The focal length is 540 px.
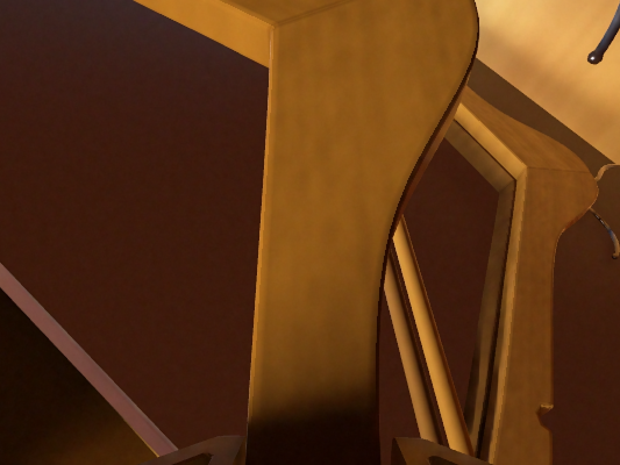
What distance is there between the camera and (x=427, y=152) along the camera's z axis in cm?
11.1

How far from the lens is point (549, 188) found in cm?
33.6

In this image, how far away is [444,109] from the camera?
114 millimetres

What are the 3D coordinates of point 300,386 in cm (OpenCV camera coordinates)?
(-0.1, 2.5, 8.7)

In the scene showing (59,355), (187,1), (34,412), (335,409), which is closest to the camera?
(335,409)

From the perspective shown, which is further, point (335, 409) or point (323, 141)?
point (323, 141)

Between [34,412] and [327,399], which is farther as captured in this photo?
[34,412]

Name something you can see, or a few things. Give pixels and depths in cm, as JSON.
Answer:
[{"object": "yellow brown wooden hanger", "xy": [544, 216], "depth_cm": 31.5}]

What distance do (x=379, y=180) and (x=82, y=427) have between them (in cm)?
157.9

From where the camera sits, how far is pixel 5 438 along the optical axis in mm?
1372

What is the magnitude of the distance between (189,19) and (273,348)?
9.4 cm

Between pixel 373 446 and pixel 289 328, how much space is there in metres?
0.02

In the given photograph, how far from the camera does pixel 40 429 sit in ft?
4.64

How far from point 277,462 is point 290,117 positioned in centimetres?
6.6

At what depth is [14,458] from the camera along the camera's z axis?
1353 mm

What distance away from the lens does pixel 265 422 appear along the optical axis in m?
0.09

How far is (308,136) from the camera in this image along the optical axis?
0.11 m

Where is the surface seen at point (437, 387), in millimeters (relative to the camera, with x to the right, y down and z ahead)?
(53, 64, 222)
